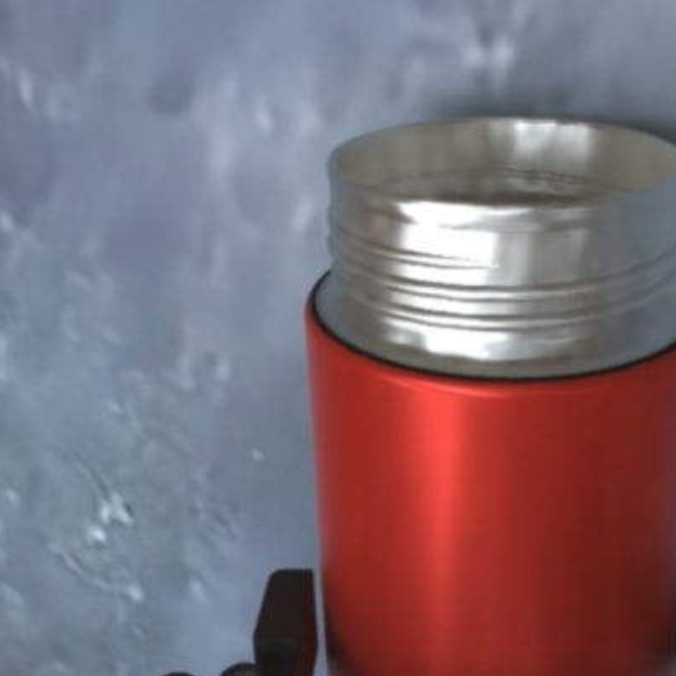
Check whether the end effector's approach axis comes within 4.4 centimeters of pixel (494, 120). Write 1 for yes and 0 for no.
0
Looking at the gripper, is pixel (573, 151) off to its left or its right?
right
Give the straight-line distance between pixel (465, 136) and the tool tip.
8.8 centimeters
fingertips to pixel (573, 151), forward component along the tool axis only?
2.7 centimeters
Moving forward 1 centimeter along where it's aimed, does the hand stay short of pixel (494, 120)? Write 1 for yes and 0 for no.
1
